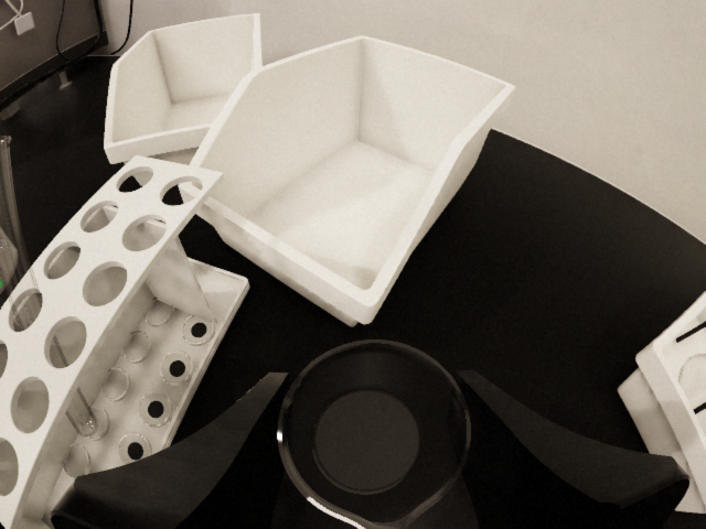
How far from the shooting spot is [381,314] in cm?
23.3

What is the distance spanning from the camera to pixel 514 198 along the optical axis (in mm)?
329

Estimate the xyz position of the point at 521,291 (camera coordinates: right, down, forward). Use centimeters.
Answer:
(13.6, 2.2, 25.5)

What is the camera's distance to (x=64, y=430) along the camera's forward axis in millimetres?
137

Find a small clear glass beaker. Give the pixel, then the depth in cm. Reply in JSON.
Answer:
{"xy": [378, 463], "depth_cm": 12.1}

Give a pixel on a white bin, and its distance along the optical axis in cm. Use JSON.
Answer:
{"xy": [320, 144], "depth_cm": 30.9}

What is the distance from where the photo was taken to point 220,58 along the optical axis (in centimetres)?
38.0

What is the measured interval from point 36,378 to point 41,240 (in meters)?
0.257

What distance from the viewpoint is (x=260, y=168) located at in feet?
0.844

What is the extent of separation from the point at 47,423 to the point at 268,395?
3.46 inches

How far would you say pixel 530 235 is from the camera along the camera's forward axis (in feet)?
0.974

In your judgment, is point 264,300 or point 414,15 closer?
point 264,300

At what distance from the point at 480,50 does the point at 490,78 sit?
0.547 ft

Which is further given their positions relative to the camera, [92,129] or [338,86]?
[92,129]

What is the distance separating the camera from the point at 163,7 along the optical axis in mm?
472

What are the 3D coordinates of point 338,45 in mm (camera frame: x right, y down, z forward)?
(-13, -191, 258)

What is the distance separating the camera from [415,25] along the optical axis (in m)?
0.368

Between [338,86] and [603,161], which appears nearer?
[338,86]

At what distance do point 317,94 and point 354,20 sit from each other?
0.758 feet
